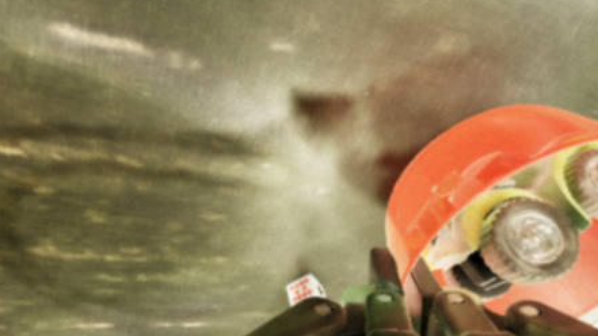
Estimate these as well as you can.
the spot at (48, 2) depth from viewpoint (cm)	14
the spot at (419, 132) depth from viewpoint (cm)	20
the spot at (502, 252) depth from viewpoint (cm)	13
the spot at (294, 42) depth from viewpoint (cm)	16
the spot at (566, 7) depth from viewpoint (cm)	18
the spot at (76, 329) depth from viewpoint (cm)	23
